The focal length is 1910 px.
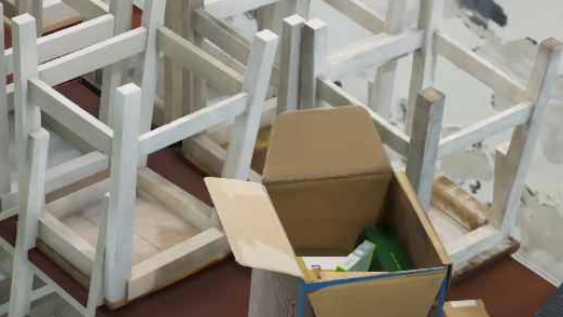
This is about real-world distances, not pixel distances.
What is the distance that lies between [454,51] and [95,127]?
2.590 feet

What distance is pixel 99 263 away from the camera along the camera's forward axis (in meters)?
3.676

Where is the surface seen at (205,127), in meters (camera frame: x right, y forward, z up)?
(-0.145, 3.644, 0.058)

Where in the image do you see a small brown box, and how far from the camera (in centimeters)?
[467,314], 360.5 centimeters

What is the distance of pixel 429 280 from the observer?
320.1 centimetres

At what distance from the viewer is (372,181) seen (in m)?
3.428

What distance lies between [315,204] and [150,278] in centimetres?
47.2

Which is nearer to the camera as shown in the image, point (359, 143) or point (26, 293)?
point (359, 143)

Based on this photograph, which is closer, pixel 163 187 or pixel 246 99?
pixel 246 99

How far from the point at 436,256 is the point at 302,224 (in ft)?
0.983

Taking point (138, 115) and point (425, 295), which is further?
point (138, 115)

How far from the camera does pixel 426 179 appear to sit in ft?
11.820

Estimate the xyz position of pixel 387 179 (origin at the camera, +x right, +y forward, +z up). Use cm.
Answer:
(19.0, 343.3, -3.8)

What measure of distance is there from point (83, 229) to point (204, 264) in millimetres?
264

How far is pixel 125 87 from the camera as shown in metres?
3.440

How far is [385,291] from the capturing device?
10.457 feet

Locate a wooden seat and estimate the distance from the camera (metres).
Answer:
[149, 235], 3.894 metres

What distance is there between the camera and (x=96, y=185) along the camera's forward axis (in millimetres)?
3954

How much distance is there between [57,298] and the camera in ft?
15.280

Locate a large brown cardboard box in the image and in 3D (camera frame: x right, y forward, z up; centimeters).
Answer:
[351, 169], at (12.4, 340.6, -2.0)
